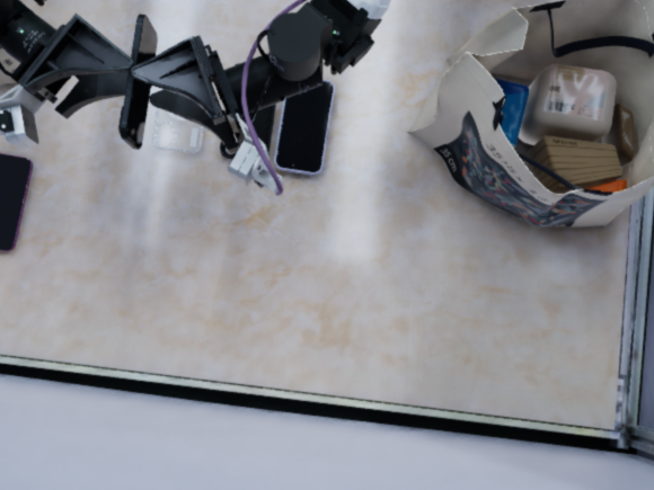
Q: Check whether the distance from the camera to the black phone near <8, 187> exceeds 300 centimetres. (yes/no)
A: no
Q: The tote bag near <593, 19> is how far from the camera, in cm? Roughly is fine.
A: The z-distance from the camera to the tote bag near <593, 19> is 103 centimetres.
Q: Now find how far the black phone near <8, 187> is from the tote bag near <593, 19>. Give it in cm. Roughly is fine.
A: The vector from the tote bag near <593, 19> to the black phone near <8, 187> has a length of 89 centimetres.
